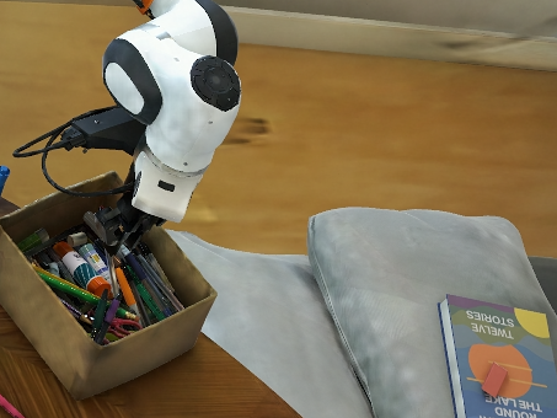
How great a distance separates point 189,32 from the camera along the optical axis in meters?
3.23

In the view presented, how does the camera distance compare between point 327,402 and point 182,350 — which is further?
point 327,402

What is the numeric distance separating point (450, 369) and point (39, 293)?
2.603 ft

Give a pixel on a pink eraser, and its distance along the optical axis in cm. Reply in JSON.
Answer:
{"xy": [493, 389], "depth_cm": 387.8}

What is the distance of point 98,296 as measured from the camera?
344.1 cm

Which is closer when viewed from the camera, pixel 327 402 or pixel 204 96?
pixel 204 96

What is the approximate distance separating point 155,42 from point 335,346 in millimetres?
912

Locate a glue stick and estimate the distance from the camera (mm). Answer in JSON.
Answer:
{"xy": [75, 269], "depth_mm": 3451}

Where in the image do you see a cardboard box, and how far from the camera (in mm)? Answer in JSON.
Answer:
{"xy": [10, 289], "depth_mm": 3396}

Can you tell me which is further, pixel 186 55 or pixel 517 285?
pixel 517 285

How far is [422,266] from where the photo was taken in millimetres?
3993

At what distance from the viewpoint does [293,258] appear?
412.0 cm

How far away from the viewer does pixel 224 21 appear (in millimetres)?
3256

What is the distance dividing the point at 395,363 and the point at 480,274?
0.23m

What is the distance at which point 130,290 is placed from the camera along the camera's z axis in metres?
3.44

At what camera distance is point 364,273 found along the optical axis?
3.95 metres

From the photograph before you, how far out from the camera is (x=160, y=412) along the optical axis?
11.163ft

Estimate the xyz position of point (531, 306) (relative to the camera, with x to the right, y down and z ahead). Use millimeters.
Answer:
(389, 150, 4095)

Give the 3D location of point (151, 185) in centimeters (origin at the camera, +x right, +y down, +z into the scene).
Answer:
(-15.3, -2.9, 322.1)

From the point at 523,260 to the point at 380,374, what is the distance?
1.271ft
